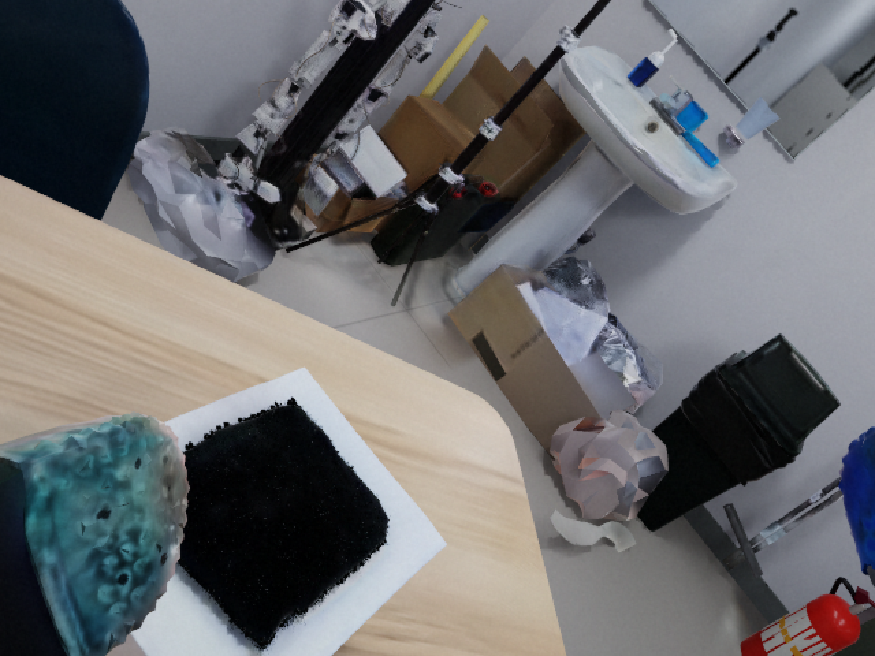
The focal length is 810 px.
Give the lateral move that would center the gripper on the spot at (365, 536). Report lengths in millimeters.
Left: 60 mm
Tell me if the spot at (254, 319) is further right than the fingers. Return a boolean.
False
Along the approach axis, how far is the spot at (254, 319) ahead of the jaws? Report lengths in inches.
14.7 in
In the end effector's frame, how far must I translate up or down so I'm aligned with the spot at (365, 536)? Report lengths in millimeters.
Down: 156 mm
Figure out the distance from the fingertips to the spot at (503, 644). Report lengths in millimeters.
406 mm
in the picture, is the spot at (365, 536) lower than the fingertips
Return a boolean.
True
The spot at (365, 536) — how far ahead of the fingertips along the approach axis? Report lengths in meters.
0.170 m
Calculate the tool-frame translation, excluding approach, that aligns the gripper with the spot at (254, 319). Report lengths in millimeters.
Left: 161 mm, then down: 145 mm
